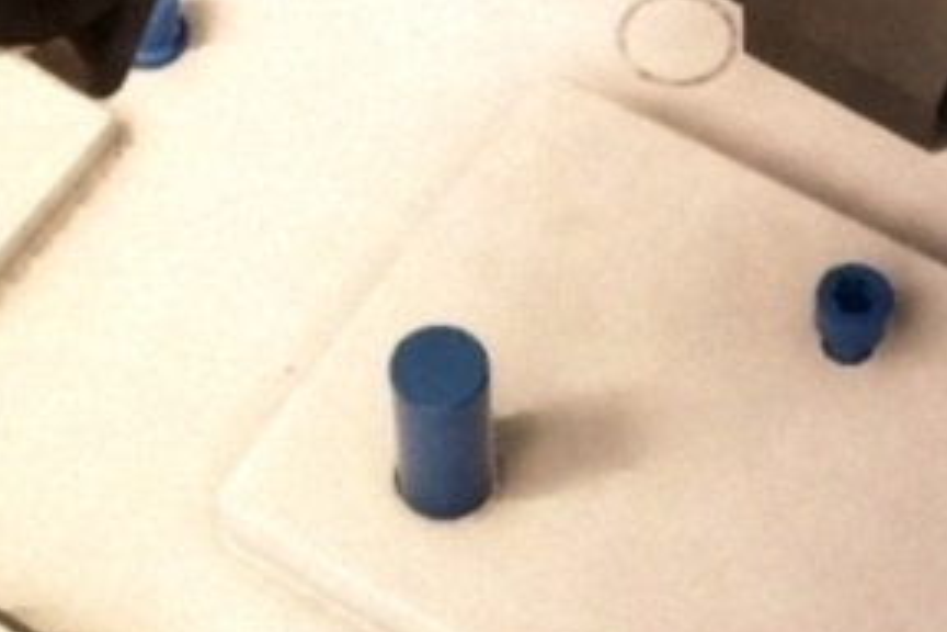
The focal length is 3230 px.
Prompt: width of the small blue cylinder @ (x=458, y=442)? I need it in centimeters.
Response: 1.6

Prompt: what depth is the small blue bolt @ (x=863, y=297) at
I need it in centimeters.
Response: 54.6

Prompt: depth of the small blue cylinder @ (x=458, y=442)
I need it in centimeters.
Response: 51.8

